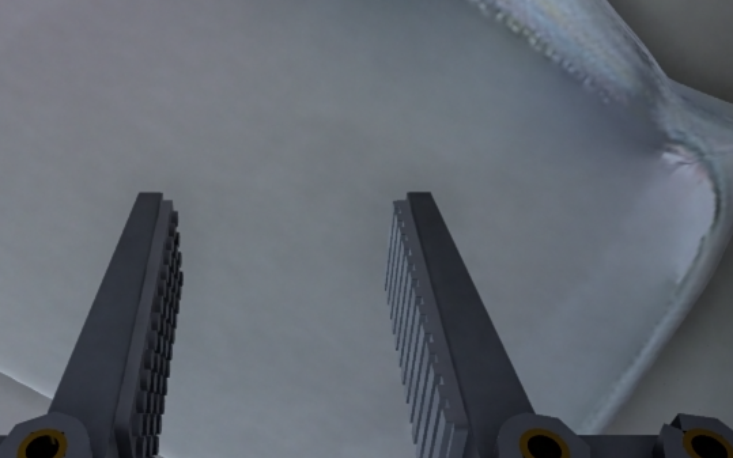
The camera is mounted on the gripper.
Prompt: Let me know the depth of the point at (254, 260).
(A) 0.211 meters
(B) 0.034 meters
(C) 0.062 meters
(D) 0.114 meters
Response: (A)

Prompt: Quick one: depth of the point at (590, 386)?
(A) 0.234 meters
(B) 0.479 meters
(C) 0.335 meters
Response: (A)

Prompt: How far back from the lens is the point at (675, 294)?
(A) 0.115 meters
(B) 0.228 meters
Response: (B)

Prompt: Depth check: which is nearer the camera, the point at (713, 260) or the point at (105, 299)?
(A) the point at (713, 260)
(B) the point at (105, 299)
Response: (B)

